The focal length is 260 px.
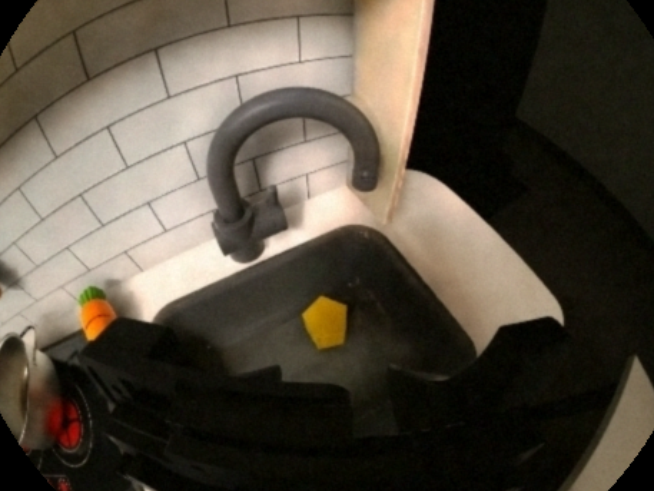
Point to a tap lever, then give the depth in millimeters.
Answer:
[274,209], 212 millimeters

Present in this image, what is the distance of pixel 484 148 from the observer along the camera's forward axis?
125.2 cm

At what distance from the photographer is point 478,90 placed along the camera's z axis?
1045 millimetres

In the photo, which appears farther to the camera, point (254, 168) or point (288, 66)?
point (254, 168)

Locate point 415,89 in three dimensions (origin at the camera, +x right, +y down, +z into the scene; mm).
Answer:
(58, -102, 142)

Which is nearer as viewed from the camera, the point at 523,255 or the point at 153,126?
the point at 153,126

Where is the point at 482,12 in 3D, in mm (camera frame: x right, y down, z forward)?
(717, -1065, 685)

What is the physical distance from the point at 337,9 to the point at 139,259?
11.01 inches

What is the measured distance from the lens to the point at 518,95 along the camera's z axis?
3.084 ft

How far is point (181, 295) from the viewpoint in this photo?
208 millimetres

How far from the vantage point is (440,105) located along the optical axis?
3.801 feet

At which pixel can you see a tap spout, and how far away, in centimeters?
(339, 110), 13.9 centimeters

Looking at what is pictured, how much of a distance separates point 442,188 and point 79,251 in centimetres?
39.5

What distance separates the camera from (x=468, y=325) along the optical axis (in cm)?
18.6

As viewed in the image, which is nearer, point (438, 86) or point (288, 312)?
point (288, 312)

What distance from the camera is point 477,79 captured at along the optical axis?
958mm

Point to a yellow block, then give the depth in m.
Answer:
(318,322), 0.215 m

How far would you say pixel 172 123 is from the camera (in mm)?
146

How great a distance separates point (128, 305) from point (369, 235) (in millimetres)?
249

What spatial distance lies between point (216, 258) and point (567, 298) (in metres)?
1.225
